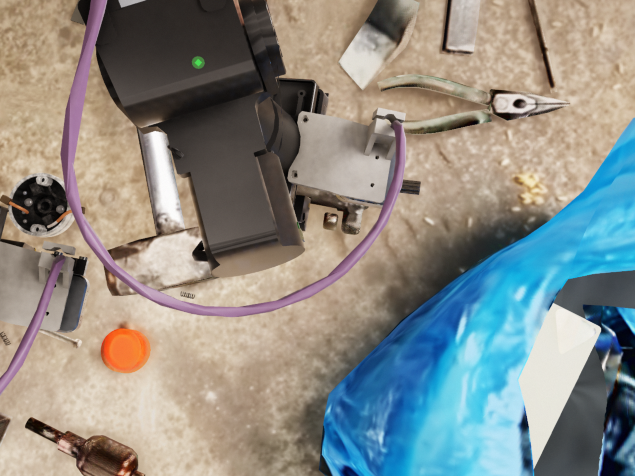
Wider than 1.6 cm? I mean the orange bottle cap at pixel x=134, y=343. yes
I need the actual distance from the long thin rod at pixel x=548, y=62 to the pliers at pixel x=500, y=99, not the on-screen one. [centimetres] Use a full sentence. As the crow flies, the long thin rod at pixel x=548, y=62 to the pliers at pixel x=500, y=99 is 5.8 cm.
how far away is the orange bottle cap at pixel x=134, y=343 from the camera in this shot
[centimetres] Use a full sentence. From where the picture was taken, the orange bottle cap at pixel x=134, y=343 is about 56.8 cm away.
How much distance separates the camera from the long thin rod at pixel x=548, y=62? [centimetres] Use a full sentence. The long thin rod at pixel x=548, y=62 is at a depth of 59.0 cm.
